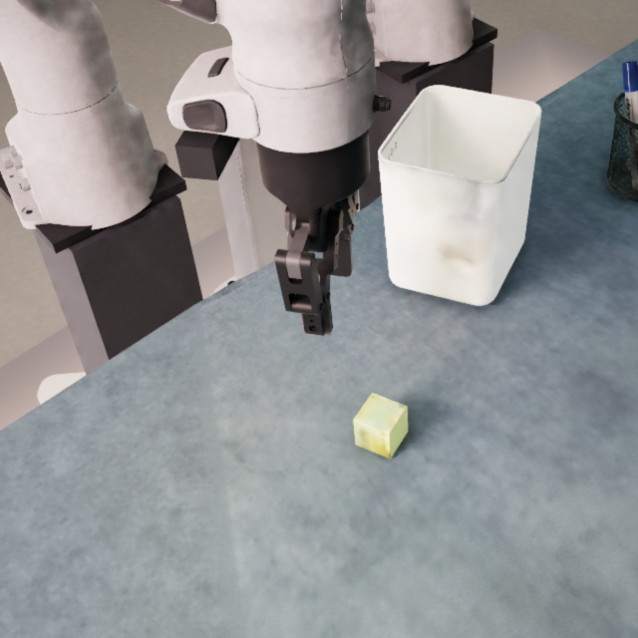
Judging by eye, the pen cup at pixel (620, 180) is 41.9 in from the camera.
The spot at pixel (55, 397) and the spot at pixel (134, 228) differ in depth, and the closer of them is the spot at pixel (55, 397).
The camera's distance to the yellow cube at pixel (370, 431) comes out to 31.9 in.
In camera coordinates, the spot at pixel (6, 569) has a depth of 30.5 in.
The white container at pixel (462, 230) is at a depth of 34.4 in.
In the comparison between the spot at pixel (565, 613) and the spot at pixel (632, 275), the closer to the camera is the spot at pixel (565, 613).
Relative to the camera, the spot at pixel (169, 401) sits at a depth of 35.1 in.
